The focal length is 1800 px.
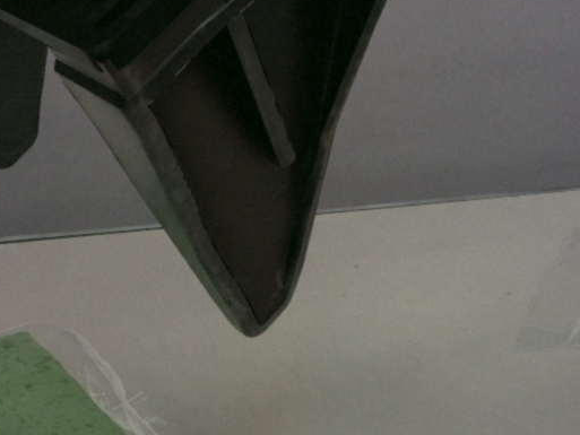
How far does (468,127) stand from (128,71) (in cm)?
44.8

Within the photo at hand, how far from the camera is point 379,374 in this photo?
54.0 centimetres

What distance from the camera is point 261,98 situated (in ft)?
0.975

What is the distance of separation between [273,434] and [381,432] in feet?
0.103

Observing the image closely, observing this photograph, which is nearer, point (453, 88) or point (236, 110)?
point (236, 110)

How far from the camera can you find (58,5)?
27.9 cm

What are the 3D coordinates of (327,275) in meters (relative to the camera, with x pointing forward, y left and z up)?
(0.585, -0.012, -0.019)

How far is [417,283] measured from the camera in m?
0.584

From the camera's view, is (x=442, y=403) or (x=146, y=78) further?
(x=442, y=403)

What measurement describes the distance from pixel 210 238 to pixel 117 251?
0.928 ft

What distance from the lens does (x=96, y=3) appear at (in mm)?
271

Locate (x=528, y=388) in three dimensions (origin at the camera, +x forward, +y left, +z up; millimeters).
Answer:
(539, -71, -51)

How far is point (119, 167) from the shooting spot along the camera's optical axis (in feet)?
2.200

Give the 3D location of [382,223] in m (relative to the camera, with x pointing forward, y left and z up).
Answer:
(0.615, -0.032, -0.002)

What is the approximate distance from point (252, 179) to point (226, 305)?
24mm

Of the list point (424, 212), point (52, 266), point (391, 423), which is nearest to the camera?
point (391, 423)

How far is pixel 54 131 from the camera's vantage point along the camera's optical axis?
655mm

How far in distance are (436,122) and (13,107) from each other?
326 millimetres

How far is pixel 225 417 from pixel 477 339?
0.090m

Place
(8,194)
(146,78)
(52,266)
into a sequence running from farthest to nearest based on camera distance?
(8,194), (52,266), (146,78)

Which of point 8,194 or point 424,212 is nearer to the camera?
point 424,212

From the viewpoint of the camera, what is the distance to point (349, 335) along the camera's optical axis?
21.91 inches

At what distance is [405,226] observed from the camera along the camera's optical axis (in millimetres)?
614
